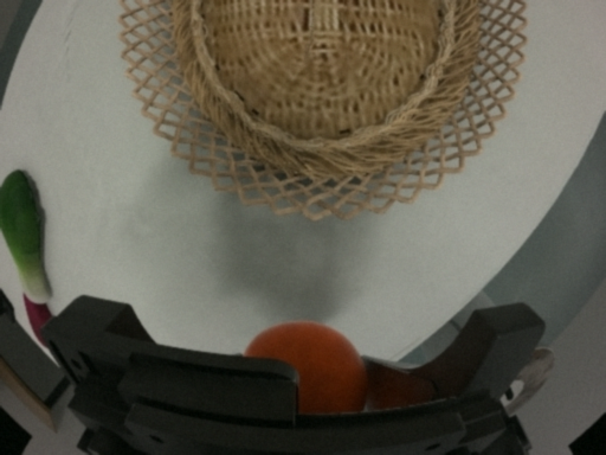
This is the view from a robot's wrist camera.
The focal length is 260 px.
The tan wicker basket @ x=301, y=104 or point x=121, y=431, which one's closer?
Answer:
Point x=121, y=431
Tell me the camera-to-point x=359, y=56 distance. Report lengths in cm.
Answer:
14.3 centimetres
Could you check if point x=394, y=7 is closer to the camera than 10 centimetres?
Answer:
Nope
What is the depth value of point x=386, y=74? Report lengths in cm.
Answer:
14.6 centimetres
